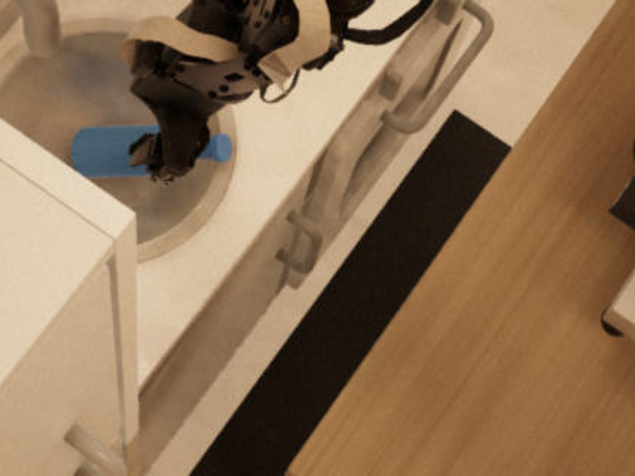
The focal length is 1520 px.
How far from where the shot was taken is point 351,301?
1408mm

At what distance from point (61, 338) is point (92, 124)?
0.457 m

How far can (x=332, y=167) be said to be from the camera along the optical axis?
1052mm

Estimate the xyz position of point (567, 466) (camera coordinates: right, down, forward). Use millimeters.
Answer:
(130, 118, 788)

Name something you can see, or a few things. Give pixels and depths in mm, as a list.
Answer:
- spout (49, 42): 813 mm

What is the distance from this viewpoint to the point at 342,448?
2.554 ft

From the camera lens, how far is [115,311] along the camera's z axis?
0.598 m

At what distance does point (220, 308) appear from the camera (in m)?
1.055

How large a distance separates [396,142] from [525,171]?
480 mm

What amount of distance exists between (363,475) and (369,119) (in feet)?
1.091

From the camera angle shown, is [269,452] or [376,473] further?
[269,452]

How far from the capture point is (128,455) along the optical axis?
2.972ft

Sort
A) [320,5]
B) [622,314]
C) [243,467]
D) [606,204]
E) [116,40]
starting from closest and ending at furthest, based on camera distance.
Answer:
[320,5] → [622,314] → [606,204] → [116,40] → [243,467]

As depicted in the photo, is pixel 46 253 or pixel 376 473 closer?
pixel 46 253

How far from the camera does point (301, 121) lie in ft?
3.044

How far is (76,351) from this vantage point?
22.34 inches

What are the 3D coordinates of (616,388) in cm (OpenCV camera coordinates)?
(15.8, 8.0, 80.4)

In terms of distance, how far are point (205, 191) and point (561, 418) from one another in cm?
25.9
